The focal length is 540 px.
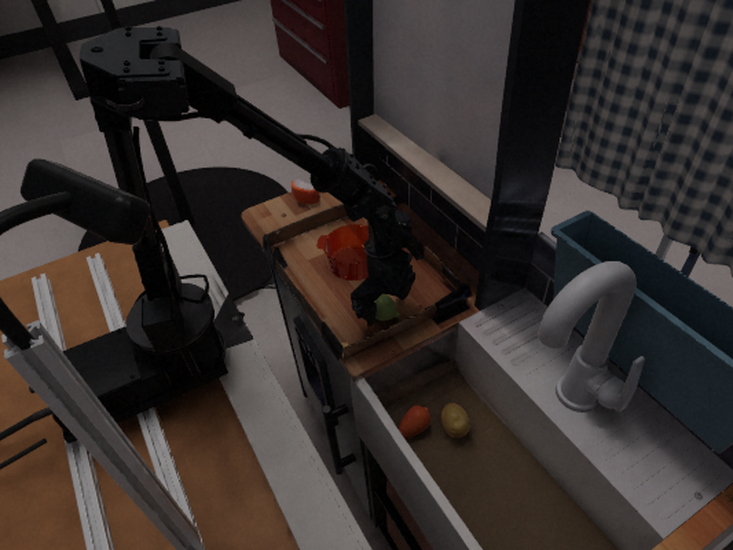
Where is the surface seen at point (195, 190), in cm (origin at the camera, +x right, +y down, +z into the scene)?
(-56.4, -28.0, 179.9)

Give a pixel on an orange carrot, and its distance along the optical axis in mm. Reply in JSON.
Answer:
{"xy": [416, 424], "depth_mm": 696}

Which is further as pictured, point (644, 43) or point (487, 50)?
point (487, 50)

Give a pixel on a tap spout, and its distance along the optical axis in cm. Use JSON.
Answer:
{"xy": [586, 290], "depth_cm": 45.5}

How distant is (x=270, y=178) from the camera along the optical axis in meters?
1.85

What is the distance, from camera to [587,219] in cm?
59.0

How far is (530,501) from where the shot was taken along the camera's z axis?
643 millimetres

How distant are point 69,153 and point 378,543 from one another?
72.74 inches

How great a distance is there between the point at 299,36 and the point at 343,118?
43.4 cm

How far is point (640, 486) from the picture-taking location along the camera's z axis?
1.820ft

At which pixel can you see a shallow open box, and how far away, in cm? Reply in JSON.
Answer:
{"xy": [318, 220], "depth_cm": 86.6}

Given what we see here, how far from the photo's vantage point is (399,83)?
2.459 feet

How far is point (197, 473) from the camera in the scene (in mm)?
607

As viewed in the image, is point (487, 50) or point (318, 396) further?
point (318, 396)

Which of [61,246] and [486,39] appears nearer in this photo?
[486,39]

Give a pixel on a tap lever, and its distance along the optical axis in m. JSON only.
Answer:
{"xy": [616, 391], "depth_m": 0.562}

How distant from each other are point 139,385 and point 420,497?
0.34m

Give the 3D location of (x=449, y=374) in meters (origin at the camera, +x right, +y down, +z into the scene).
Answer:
(0.118, 0.143, 0.778)

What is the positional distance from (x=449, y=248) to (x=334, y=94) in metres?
1.55

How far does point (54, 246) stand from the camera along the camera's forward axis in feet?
5.58

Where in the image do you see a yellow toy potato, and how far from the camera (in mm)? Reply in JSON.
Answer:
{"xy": [450, 415], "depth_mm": 694}

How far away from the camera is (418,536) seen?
2.710 feet
